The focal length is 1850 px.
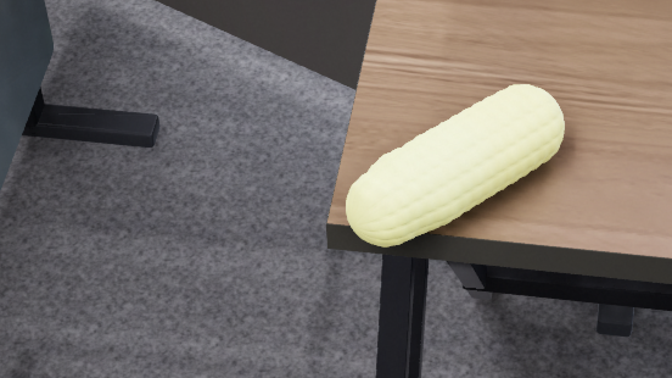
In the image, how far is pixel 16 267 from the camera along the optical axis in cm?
163.7

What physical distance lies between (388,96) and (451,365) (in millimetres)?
821

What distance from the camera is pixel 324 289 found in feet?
5.270

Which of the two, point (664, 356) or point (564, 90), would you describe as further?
point (664, 356)

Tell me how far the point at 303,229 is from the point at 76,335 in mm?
224

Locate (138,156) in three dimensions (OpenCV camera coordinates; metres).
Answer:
(-0.184, -0.030, 1.720)

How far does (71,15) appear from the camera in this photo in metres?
1.852

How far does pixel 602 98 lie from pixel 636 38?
38 millimetres

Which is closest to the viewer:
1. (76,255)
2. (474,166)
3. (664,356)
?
(474,166)

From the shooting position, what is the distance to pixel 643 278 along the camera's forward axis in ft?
2.295

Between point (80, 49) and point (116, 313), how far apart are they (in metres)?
0.335

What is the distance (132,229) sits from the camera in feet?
5.448

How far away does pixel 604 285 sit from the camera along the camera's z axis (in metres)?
1.457

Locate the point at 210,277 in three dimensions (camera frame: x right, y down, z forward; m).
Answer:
(-0.110, 0.077, 1.621)

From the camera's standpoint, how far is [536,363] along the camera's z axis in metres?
1.545

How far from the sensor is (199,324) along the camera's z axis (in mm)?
1586

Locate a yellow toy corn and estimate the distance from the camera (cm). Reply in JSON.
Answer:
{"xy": [407, 190], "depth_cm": 67.6}

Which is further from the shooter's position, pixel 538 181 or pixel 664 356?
pixel 664 356
